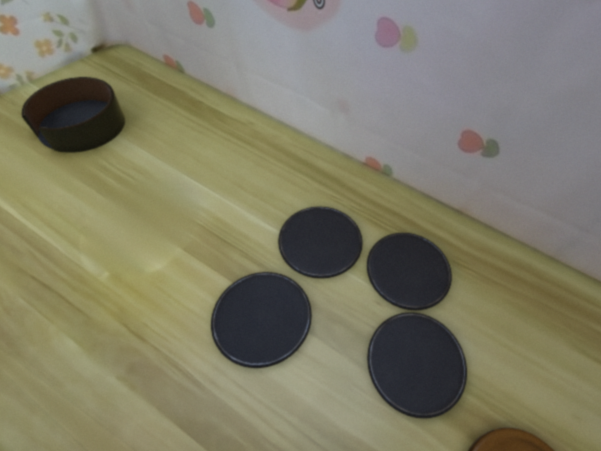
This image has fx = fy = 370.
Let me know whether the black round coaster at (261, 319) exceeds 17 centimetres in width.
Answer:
no
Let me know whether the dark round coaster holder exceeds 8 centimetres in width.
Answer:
yes
